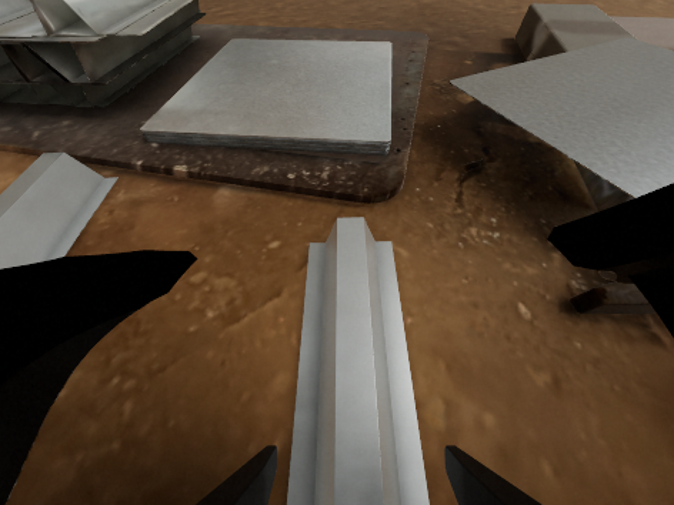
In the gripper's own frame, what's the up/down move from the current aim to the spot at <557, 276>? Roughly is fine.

8 cm up.

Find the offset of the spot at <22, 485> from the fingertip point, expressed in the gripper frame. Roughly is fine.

19 cm to the left, then 4 cm down, then 4 cm forward.

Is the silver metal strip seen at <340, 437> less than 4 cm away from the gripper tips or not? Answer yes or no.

Yes.

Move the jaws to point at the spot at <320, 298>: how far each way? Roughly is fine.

3 cm to the left, then 6 cm up.

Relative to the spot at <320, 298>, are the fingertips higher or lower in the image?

Lower.

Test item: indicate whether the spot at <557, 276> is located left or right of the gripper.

Right.

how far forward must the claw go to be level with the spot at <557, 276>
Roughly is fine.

9 cm.

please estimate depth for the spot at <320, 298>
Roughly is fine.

18 cm.

